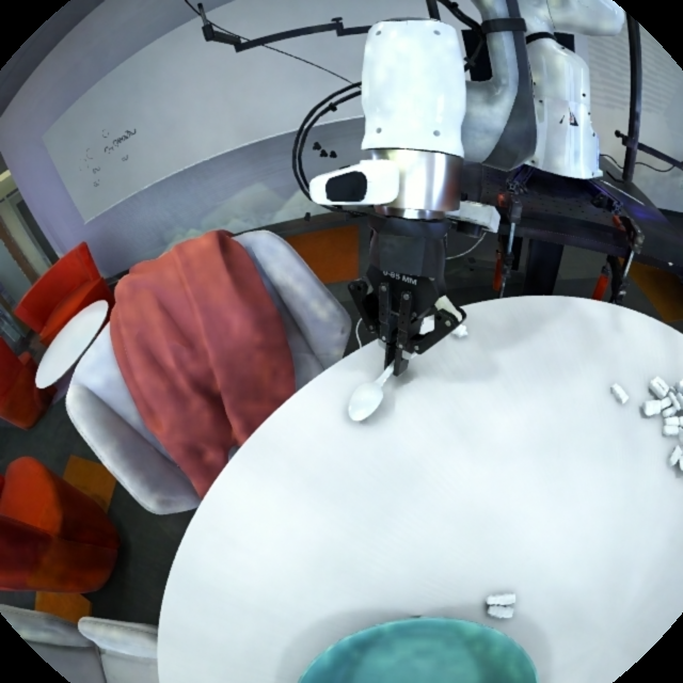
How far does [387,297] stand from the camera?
0.284 metres

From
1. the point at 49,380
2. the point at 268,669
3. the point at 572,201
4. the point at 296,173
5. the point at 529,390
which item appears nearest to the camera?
the point at 268,669

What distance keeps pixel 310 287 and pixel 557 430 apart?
475 mm

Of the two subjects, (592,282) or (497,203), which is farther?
(592,282)

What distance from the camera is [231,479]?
30.0 centimetres

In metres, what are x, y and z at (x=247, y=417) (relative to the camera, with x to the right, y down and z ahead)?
(-0.172, 0.139, 0.517)

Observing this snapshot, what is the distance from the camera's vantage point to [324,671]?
130 mm

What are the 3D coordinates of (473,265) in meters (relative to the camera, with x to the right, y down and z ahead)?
(0.742, -0.430, 1.544)

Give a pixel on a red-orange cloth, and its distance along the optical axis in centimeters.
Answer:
[196, 368], 46.3 centimeters

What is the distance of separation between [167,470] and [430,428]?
0.479m

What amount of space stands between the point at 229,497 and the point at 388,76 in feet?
1.368

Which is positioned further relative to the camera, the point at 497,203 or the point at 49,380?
the point at 49,380

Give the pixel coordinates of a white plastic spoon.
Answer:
[363,399]

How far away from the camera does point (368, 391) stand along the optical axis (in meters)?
0.310

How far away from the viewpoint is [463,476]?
0.254 m

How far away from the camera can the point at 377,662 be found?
0.146m

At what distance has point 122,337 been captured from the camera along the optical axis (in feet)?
1.273

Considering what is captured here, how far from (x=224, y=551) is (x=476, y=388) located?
1.076 feet

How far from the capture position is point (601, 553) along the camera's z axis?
0.155 m
